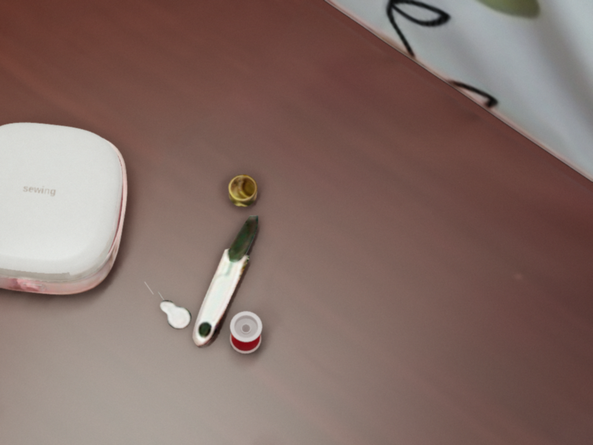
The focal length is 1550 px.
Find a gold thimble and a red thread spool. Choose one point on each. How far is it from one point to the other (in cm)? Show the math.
Gold thimble: at (243, 187), depth ≈ 115.9 cm
Red thread spool: at (243, 322), depth ≈ 109.7 cm
Offset in the image plane ≈ 9.7 cm
Depth offset = 115.9 - 109.7 = 6.2 cm
Distance = √(offset in the image plane² + depth offset²) = √(9.7² + 6.2²) = 11.5 cm
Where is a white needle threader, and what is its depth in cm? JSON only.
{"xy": [178, 320], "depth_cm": 111.6}
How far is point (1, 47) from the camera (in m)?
1.198
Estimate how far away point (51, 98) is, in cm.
118.3
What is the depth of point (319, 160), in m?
1.173
